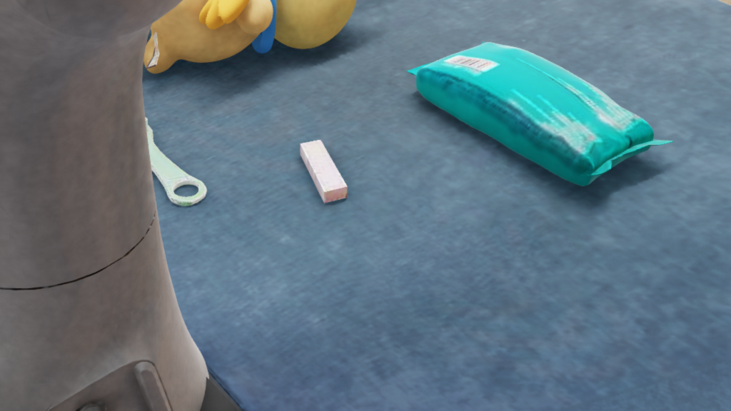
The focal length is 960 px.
(1) distance from camera to the light green brush near (174, 178) (mm)?
Solution: Its depth is about 741 mm.
(2) what depth is pixel (200, 185) at
I need it in mm.
Solution: 736 mm, roughly.
(3) Distance of pixel (104, 330) from the lens (mm)?
Solution: It's roughly 474 mm from the lens.
(4) Pixel (8, 145) is further than pixel (144, 8) by how much (mm)?
Solution: 69 mm, approximately.
